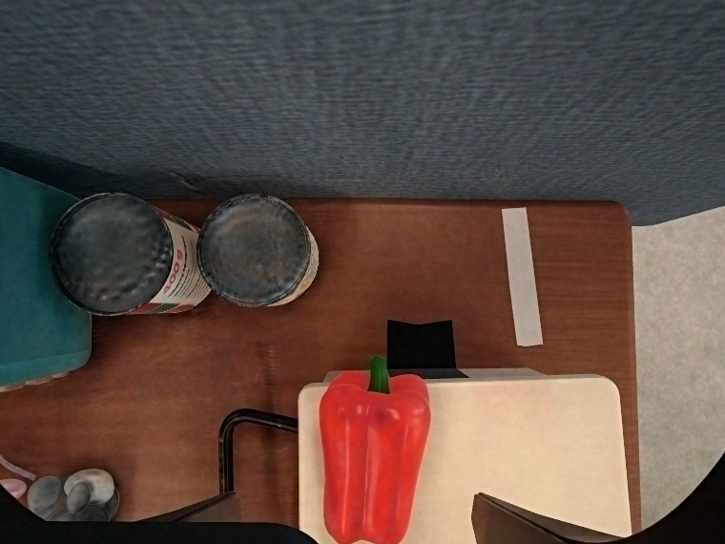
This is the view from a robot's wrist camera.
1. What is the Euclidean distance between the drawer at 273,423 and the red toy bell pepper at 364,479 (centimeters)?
roughly 11.2 centimeters
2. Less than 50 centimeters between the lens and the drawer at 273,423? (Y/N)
Y.
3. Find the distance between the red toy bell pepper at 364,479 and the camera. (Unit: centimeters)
About 17.6 centimeters from the camera.
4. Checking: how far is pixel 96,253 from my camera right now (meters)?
Approximately 0.248 meters.
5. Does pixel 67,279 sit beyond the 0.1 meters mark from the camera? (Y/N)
Y.
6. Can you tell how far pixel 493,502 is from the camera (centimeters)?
The camera is 13.1 centimeters from pixel 493,502.
